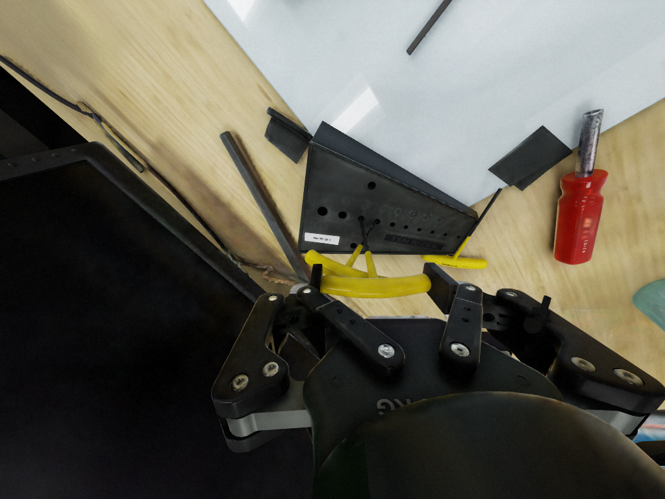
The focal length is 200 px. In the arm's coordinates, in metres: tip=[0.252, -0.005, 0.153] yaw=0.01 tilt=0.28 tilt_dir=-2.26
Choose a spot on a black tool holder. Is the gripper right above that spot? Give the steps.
Black tool holder: at (423, 208)
Spot straight below the gripper: (372, 227)
Error right in the picture ≈ 0.052 m
Error up in the picture ≈ 0.022 m
Picture right, in the arm's axes = (cos(yaw), sin(yaw)) = (cos(0.01), sin(0.01)) = (1.000, 0.010)
Picture up, in the arm's axes = (-sin(yaw), cos(yaw)) = (-0.010, 1.000)
Move = error right × picture right + error up × picture up = 0.052 × (1.000, 0.010) + 0.022 × (-0.010, 1.000) = (0.052, 0.023) m
New position = tip + move = (0.252, -0.005) + (0.052, 0.023) = (0.304, 0.018) m
Length of the move = √(0.052² + 0.023²) = 0.057 m
Lined up (within 0.02 m)? 0.057 ≥ 0.02, so no
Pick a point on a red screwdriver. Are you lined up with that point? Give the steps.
Red screwdriver: at (574, 249)
Spot straight below the gripper: (372, 227)
Error right in the picture ≈ 0.211 m
Error up in the picture ≈ -0.014 m
Picture right, in the arm's axes = (cos(yaw), sin(yaw)) = (cos(0.01), sin(0.01)) = (1.000, 0.010)
Picture up, in the arm's axes = (-sin(yaw), cos(yaw)) = (-0.010, 1.000)
Move = error right × picture right + error up × picture up = 0.211 × (1.000, 0.010) + (-0.014) × (-0.010, 1.000) = (0.211, -0.012) m
New position = tip + move = (0.252, -0.005) + (0.211, -0.012) = (0.463, -0.017) m
Length of the move = √(0.211² + (-0.012)²) = 0.211 m
Lined up (within 0.02 m)? 0.211 ≥ 0.02, so no
